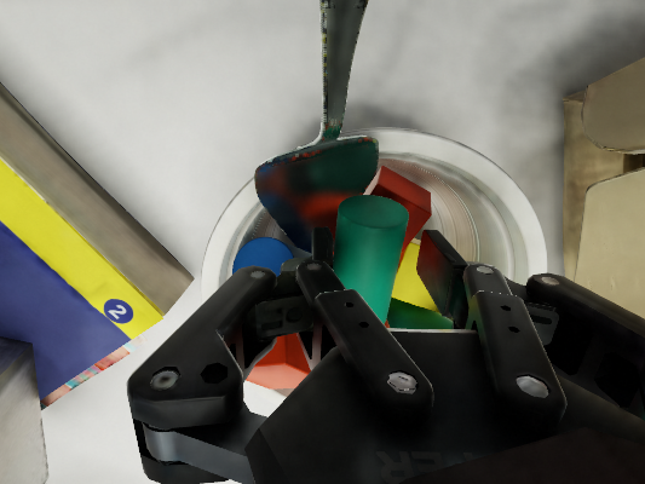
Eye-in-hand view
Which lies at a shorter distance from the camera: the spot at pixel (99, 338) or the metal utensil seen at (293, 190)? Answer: The metal utensil seen at (293, 190)
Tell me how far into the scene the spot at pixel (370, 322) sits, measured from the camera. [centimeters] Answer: Around 9.1 cm
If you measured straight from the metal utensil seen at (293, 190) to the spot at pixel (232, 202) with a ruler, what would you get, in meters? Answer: Around 0.025 m
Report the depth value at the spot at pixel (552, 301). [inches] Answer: Around 4.7 in
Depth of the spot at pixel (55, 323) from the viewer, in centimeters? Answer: Around 18.8 cm
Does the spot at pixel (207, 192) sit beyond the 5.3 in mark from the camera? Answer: Yep
